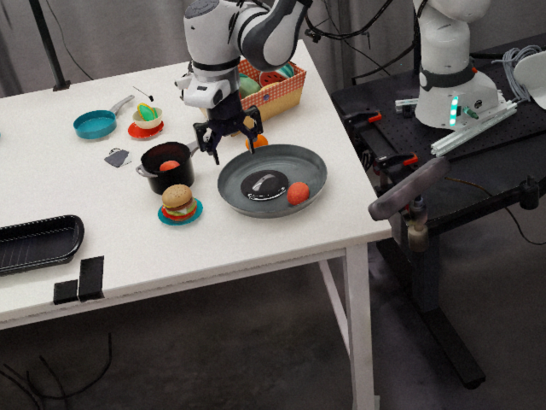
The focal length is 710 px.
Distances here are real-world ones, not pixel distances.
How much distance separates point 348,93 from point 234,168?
48.7cm

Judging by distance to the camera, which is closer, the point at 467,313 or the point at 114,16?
the point at 467,313

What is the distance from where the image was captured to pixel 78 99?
206.6cm

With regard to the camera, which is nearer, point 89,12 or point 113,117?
point 113,117

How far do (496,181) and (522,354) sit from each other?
737 mm

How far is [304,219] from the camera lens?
1.532m

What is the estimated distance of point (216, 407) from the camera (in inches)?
82.73

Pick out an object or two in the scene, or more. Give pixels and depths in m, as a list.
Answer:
- black pot lid (254, 190): 1.603 m
- black baking tray (1, 253): 1.572 m
- small teal plate (159, 212): 1.599 m
- dark gray frying pan (305, 161): 1.677 m

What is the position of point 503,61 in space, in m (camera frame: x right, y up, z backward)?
(0.591, 0.368, -1.822)

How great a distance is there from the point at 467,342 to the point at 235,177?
3.197 feet

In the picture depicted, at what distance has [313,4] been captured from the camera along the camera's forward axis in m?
2.664

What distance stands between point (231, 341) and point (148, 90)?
0.831 metres

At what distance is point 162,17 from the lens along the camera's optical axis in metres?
2.612

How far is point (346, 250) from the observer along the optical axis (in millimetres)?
1507

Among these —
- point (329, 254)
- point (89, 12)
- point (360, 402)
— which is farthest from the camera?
point (89, 12)

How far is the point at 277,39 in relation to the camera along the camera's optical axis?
1298 millimetres

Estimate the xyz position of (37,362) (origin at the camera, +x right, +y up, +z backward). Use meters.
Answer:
(-0.762, -0.510, -2.318)

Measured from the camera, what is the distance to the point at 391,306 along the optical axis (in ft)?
7.608
